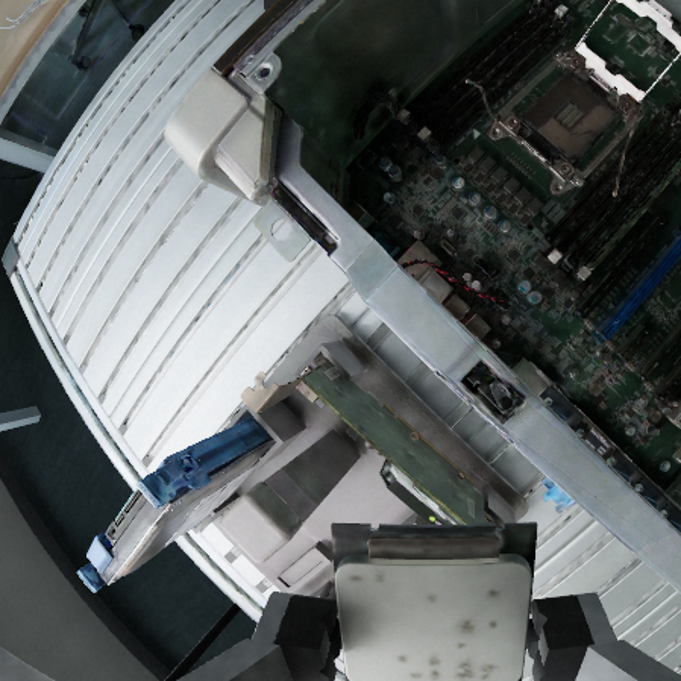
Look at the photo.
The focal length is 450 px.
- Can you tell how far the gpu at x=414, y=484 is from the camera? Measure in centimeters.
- 23.7 centimetres.
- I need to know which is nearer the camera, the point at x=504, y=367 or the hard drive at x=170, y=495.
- The point at x=504, y=367.
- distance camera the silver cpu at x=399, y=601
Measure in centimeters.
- 8.6 centimetres.
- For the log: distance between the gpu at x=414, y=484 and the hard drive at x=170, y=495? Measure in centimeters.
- 13.0 centimetres.
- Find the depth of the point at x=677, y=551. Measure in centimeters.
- 11.5 centimetres.
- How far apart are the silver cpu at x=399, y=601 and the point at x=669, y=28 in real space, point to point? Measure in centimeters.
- 32.5 centimetres.
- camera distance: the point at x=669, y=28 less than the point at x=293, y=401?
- Yes.
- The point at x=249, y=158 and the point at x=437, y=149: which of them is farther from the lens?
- The point at x=437, y=149.
